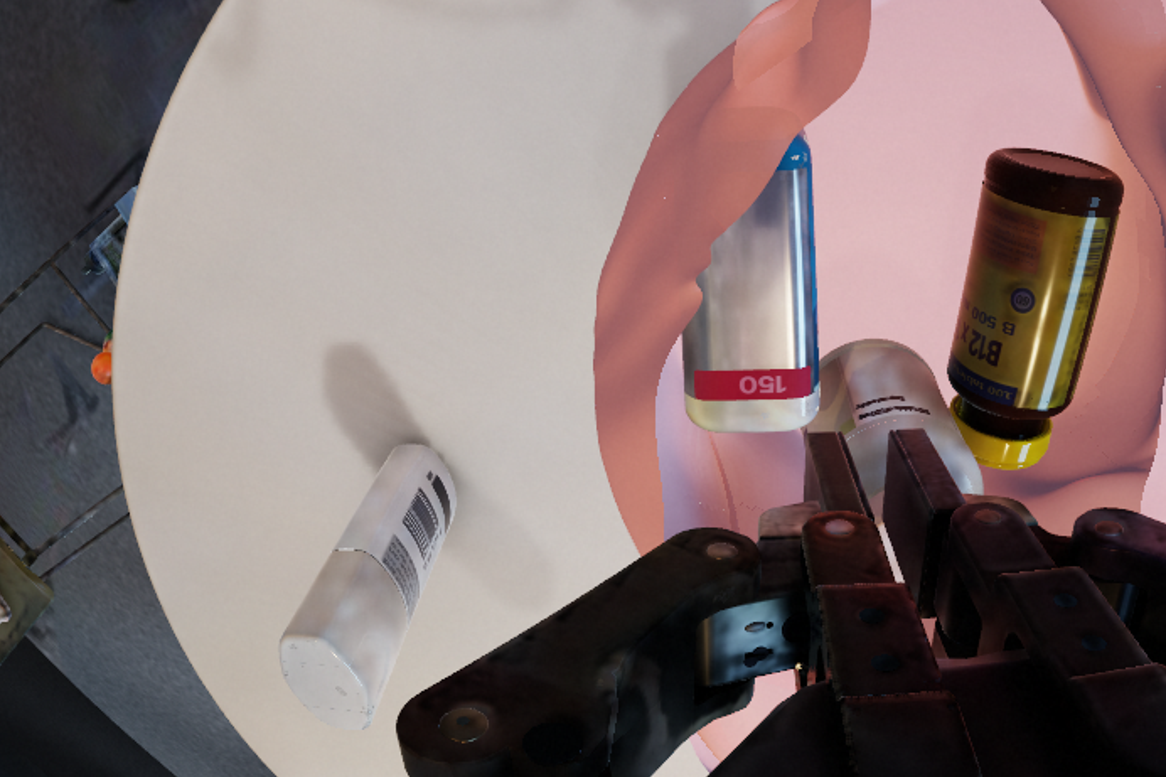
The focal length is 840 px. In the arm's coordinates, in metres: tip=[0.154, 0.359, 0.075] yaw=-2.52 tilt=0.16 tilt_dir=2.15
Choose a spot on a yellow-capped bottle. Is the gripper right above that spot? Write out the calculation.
Yellow-capped bottle: at (1072, 228)
Where the gripper would land: (815, 311)
Error right in the picture ≈ 0.081 m
Error up in the picture ≈ 0.024 m
Picture right, in the arm's axes = (cos(yaw), sin(yaw)) = (cos(-2.52), sin(-2.52)) = (-0.813, -0.582)
Picture up, in the arm's axes = (-sin(yaw), cos(yaw)) = (0.582, -0.813)
Move = error right * picture right + error up * picture up = 0.081 * (-0.813, -0.582) + 0.024 * (0.582, -0.813) = (-0.052, -0.067) m
Target = tip + move = (0.154, 0.359) + (-0.052, -0.067) = (0.102, 0.292) m
Distance to move = sqrt((-0.052)^2 + (-0.067)^2) = 0.085 m
Lined up (within 0.02 m)? 0.085 >= 0.02, so no
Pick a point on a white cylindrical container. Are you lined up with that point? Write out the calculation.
White cylindrical container: at (393, 535)
Where the gripper would land: (815, 311)
Error right in the picture ≈ -0.144 m
Error up in the picture ≈ -0.088 m
Picture right, in the arm's axes = (cos(yaw), sin(yaw)) = (cos(-2.52), sin(-2.52)) = (-0.813, -0.582)
Picture up, in the arm's axes = (-sin(yaw), cos(yaw)) = (0.582, -0.813)
Move = error right * picture right + error up * picture up = -0.144 * (-0.813, -0.582) + (-0.088) * (0.582, -0.813) = (0.066, 0.155) m
Target = tip + move = (0.154, 0.359) + (0.066, 0.155) = (0.220, 0.514) m
Distance to move = sqrt(0.066^2 + 0.155^2) = 0.168 m
Lined up (within 0.02 m)? 0.168 >= 0.02, so no
